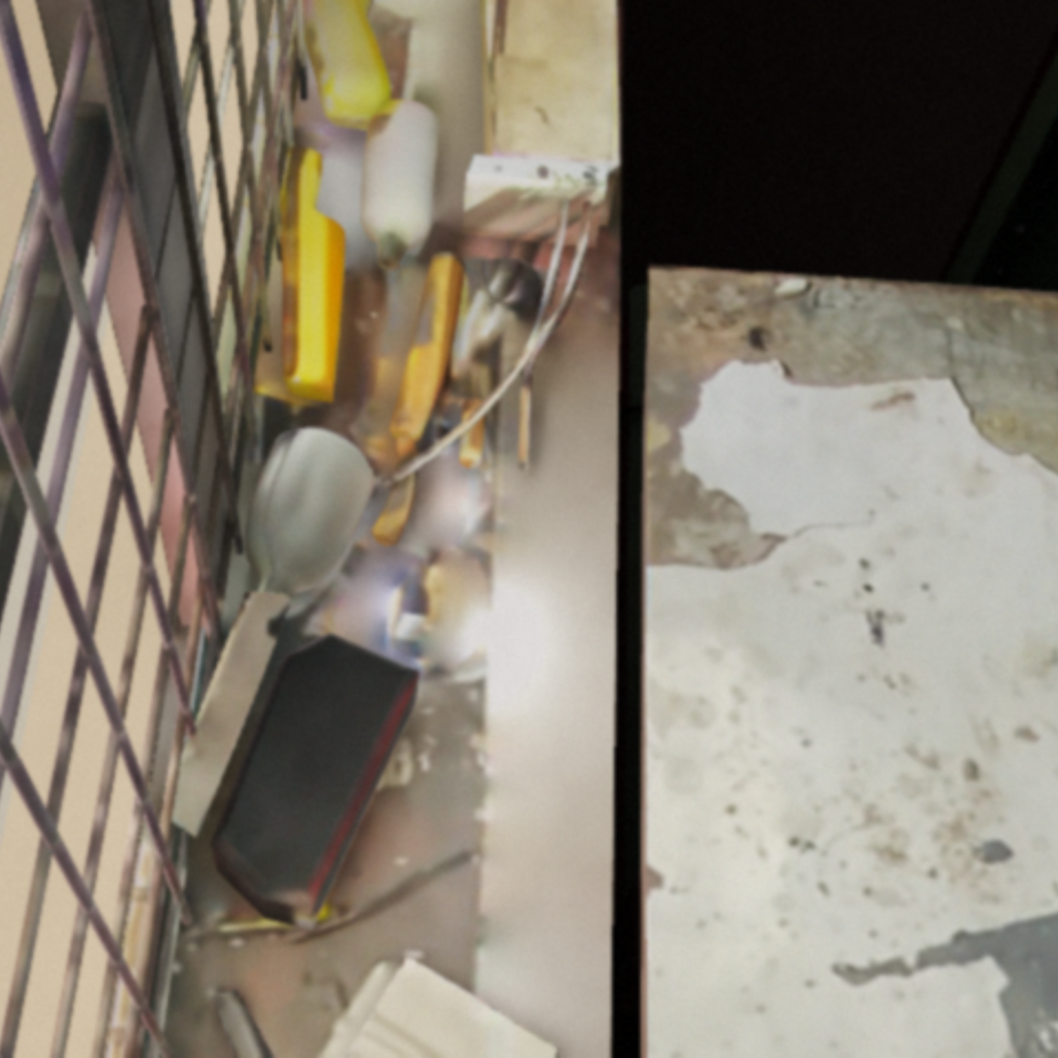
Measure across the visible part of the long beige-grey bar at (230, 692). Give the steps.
True size ≈ 9.4 cm
Edge pixels: (178, 826), (270, 592)
Size in pixels = √((270 - 178)² + (826 - 592)²) = 251 px
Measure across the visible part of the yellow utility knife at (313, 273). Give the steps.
True size ≈ 2.7 cm
Edge pixels: (282, 273), (344, 273)
Size in pixels = 344 - 282 = 62 px
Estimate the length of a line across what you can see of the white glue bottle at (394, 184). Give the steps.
True size ≈ 3.2 cm
Edge pixels: (362, 182), (432, 188)
Size in pixels = √((432 - 362)² + (188 - 182)²) = 70 px
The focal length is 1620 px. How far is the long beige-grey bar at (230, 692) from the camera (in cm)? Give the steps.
Depth = focal length × true size / size in pixels = 1620 × 9.4 / 251 = 60.7 cm
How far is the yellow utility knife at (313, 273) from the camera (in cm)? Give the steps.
Depth = focal length × true size / size in pixels = 1620 × 2.7 / 62 = 70.5 cm
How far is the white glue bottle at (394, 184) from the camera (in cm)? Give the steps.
Depth = focal length × true size / size in pixels = 1620 × 3.2 / 70 = 74.1 cm
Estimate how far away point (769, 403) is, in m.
0.630
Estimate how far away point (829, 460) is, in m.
0.618
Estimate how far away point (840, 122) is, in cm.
173.4
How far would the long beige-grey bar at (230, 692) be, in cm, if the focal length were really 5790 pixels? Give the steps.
Depth = focal length × true size / size in pixels = 5790 × 9.4 / 251 = 216.8 cm
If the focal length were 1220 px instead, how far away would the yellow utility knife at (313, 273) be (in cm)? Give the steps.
Depth = focal length × true size / size in pixels = 1220 × 2.7 / 62 = 53.1 cm
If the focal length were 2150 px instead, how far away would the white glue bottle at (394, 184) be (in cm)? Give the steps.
Depth = focal length × true size / size in pixels = 2150 × 3.2 / 70 = 98.3 cm
